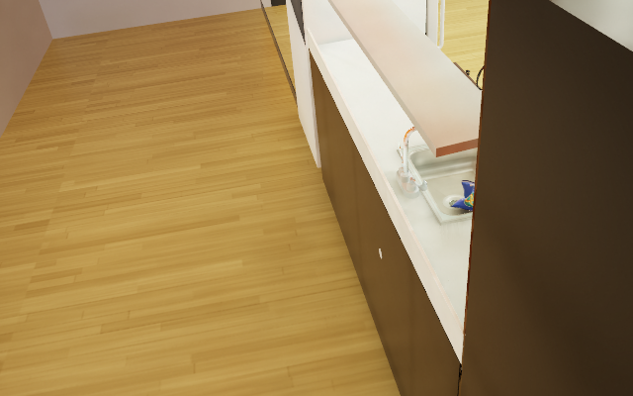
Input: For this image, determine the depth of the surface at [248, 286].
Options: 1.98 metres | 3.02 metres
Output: 3.02 metres
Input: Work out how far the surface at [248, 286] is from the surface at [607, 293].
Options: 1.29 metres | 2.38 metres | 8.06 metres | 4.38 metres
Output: 2.38 metres
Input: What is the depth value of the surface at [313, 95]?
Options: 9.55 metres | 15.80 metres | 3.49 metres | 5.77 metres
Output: 3.49 metres
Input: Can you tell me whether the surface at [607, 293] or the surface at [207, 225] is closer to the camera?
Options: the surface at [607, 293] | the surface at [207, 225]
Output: the surface at [607, 293]
